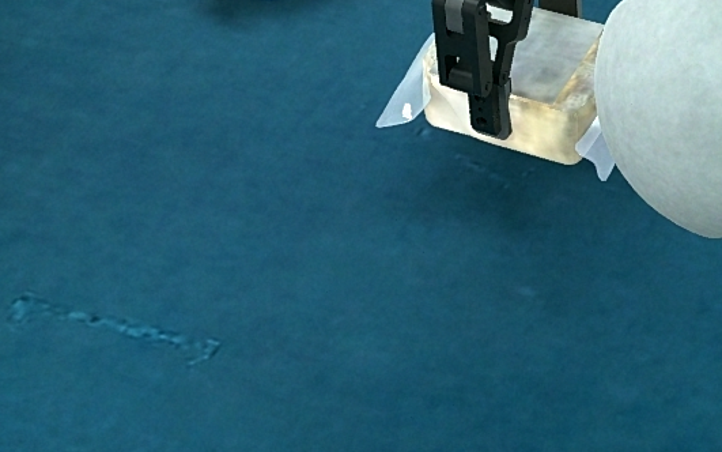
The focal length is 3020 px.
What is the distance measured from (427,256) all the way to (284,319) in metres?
0.084

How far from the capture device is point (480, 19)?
1468mm

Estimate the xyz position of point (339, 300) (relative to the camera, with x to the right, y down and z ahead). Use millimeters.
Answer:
(-11, 38, 1543)

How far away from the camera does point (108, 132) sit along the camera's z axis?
5.455 feet

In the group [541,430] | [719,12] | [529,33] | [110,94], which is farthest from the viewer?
[110,94]

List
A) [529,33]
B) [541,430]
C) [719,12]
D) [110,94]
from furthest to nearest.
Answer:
1. [110,94]
2. [529,33]
3. [541,430]
4. [719,12]

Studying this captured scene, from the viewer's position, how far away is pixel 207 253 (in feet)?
5.180

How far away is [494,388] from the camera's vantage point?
1.484 metres

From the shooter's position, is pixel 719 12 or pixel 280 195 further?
pixel 280 195

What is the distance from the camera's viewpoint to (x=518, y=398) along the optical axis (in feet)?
4.847

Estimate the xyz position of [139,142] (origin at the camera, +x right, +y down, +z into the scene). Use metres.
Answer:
(-0.122, -0.046, 1.654)

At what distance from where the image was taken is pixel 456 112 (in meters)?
1.557

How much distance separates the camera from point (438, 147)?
162.7 centimetres

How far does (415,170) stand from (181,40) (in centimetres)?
18.5

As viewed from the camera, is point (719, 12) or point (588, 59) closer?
point (719, 12)

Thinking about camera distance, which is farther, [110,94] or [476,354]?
[110,94]

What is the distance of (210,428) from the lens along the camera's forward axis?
1.481m

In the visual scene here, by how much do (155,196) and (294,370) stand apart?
0.161 metres

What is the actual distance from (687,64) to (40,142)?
668 millimetres

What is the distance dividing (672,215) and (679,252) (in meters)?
0.448

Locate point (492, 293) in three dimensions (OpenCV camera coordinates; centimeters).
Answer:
(6.7, 3.4, 153.6)

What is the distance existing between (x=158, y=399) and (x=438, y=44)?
224 mm

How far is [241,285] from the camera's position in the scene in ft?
5.112
